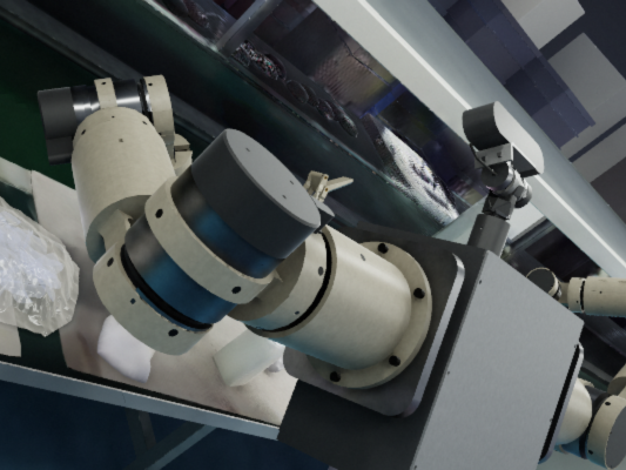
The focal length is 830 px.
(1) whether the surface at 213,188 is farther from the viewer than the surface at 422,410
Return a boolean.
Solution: false
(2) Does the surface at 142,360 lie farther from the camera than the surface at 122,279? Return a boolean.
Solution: true
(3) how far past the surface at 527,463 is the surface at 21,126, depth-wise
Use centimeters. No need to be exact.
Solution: roughly 30 cm
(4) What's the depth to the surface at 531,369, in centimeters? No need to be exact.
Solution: roughly 97 cm
